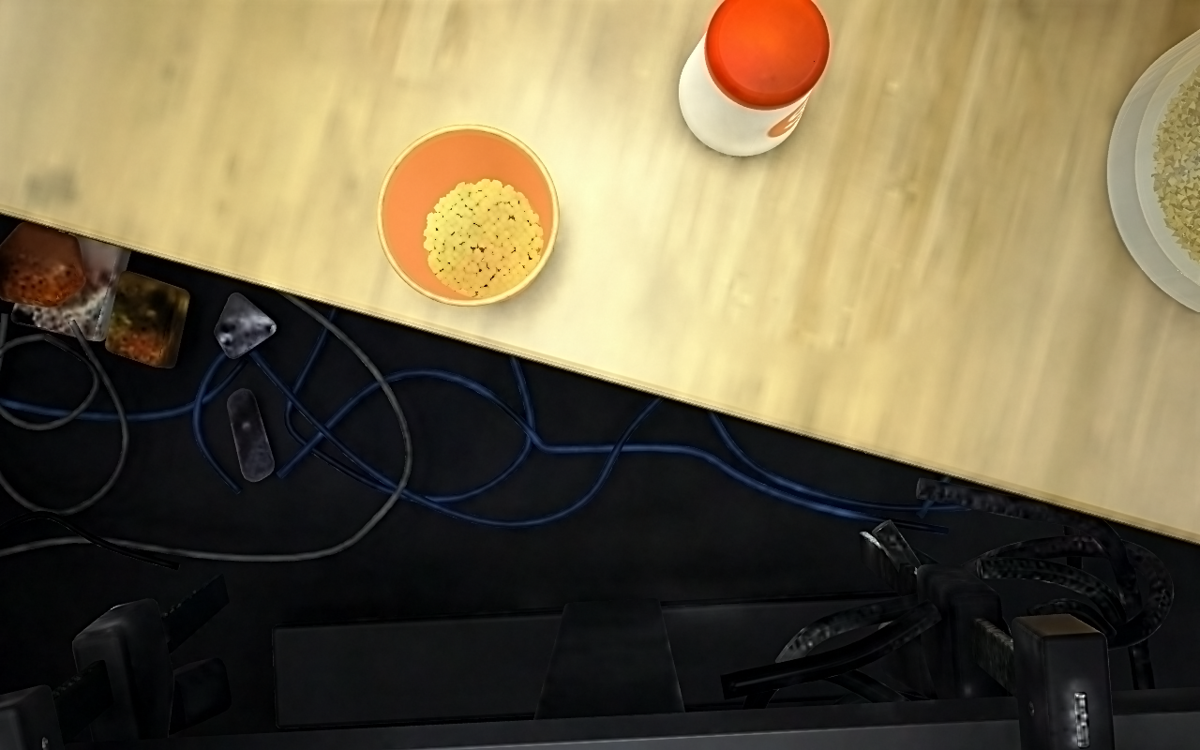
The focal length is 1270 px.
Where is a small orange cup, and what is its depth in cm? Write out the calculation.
Position in the image: (404, 205)
Endpoints: (376, 215), (559, 215)
Size in pixels = 559 - 376 = 183 px
Actual size: about 4.1 cm
Depth = focal length * actual size / size in pixels = 1270 * 4.1 / 183 = 28.5 cm
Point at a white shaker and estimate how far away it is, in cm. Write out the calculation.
Position in the image: (735, 71)
Endpoints: (699, 43), (808, 97)
Size in pixels = sqrt((808 - 699)^2 + (97 - 43)^2) = 122 px
Actual size: about 2.9 cm
Depth = focal length * actual size / size in pixels = 1270 * 2.9 / 122 = 30.2 cm
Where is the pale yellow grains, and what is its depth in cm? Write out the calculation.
Position in the image: (518, 220)
Endpoints: (496, 246), (516, 193)
Size in pixels = sqrt((516 - 496)^2 + (246 - 193)^2) = 57 px
Actual size: about 1.5 cm
Depth = focal length * actual size / size in pixels = 1270 * 1.5 / 57 = 33.4 cm
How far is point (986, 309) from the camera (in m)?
0.340
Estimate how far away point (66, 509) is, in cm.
104.5
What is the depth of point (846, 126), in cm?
34.0
